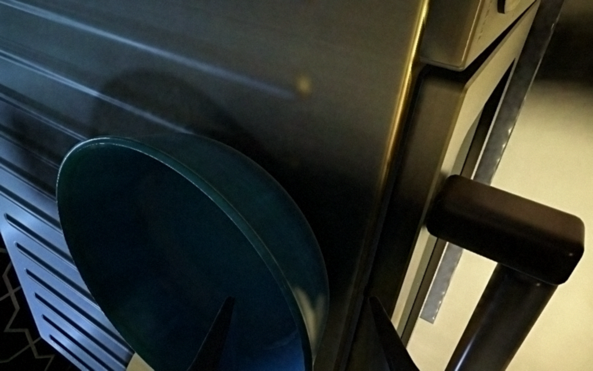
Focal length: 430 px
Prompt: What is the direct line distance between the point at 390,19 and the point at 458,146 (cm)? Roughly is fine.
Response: Approx. 5 cm

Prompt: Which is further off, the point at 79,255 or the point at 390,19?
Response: The point at 79,255

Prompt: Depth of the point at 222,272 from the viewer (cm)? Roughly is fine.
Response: Approx. 19 cm

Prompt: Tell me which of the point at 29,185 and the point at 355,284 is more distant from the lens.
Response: The point at 29,185

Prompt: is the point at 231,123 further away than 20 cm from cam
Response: No

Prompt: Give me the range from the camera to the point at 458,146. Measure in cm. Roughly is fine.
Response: Approx. 14 cm

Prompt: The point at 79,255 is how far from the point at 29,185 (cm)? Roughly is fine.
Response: Approx. 12 cm

